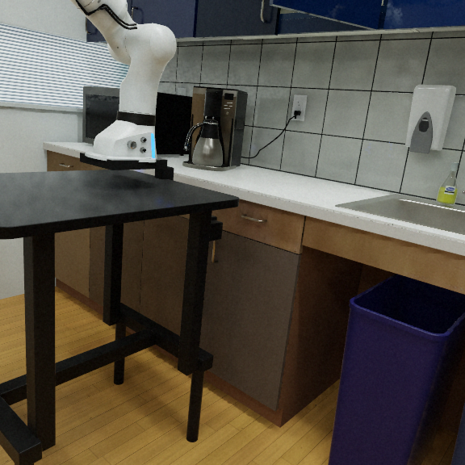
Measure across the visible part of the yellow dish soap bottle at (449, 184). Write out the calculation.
Physical span ≈ 15.8 cm
Edge pixels: (444, 204), (455, 162)
Span in pixels = √((455 - 444)² + (204 - 162)²) = 43 px
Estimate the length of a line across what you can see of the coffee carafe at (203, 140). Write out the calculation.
Physical span ≈ 18.9 cm
Edge pixels: (203, 122), (203, 165)
Span in pixels = 165 - 122 = 43 px
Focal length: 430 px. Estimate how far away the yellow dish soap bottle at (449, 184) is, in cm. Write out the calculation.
Depth = focal length · physical span / span in pixels = 430 · 15.8 / 43 = 158.0 cm
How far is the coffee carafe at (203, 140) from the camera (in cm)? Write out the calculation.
Depth = focal length · physical span / span in pixels = 430 · 18.9 / 43 = 189.0 cm
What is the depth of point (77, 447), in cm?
149.3
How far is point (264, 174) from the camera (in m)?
2.00
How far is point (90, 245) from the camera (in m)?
2.32
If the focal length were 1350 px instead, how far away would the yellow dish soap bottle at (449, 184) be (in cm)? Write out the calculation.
Depth = focal length · physical span / span in pixels = 1350 · 15.8 / 43 = 496.0 cm
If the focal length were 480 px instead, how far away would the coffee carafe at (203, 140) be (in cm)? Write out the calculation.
Depth = focal length · physical span / span in pixels = 480 · 18.9 / 43 = 211.0 cm
